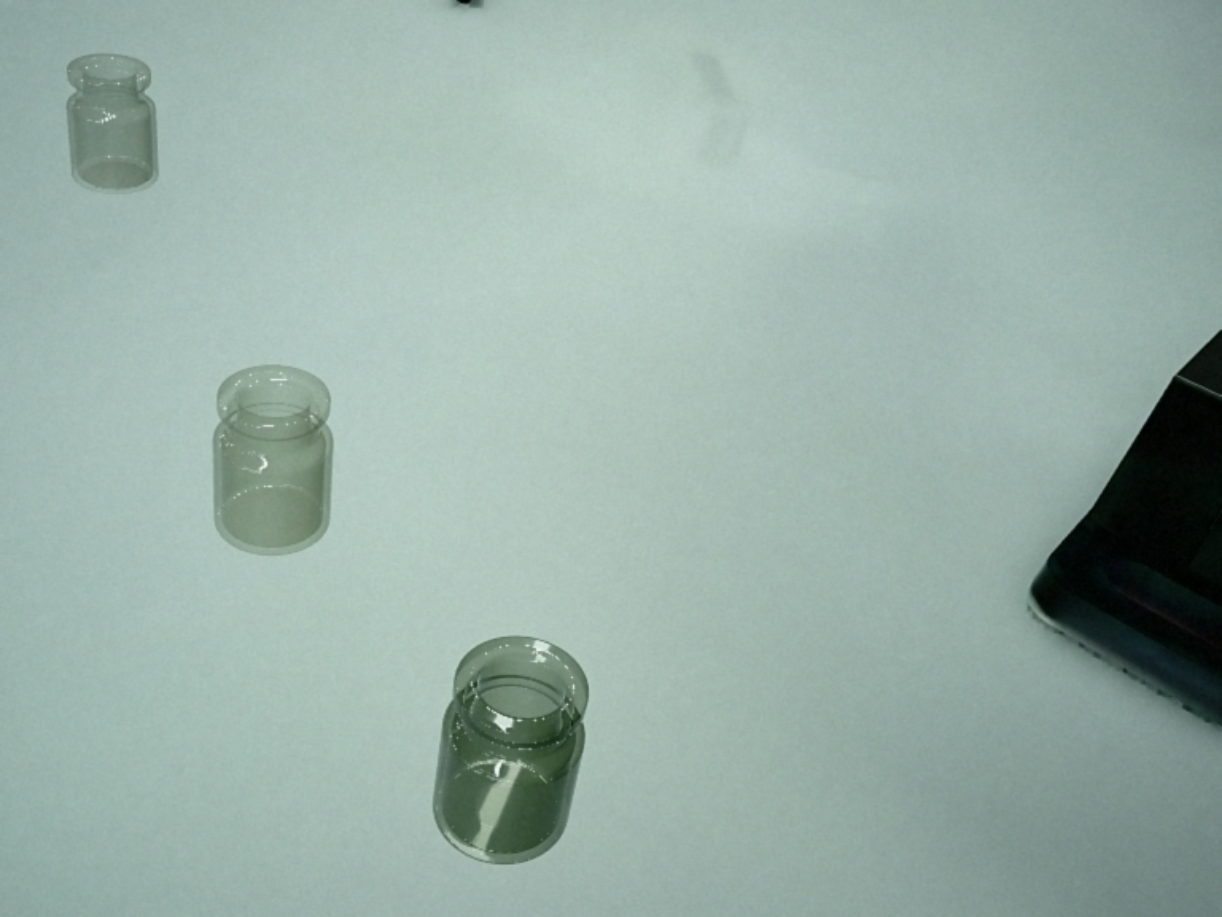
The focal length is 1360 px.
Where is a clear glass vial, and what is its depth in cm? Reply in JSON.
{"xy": [250, 508], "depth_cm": 24.4}
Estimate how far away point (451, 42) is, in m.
0.470
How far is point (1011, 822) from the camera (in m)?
0.229
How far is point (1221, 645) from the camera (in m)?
0.272
